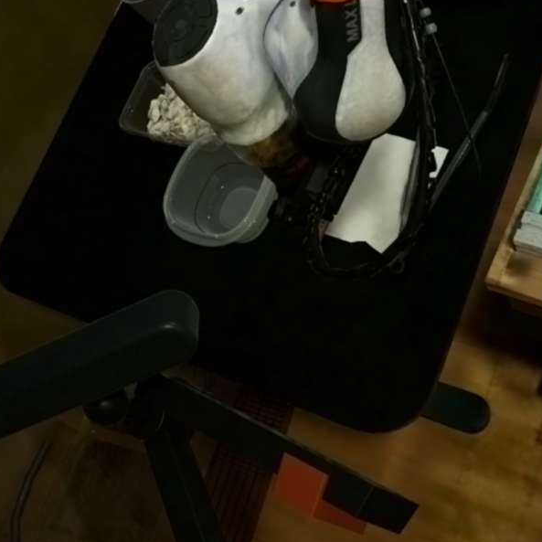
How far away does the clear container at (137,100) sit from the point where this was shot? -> about 1.18 meters
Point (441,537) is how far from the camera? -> about 1.51 meters
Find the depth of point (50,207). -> about 1.26 meters
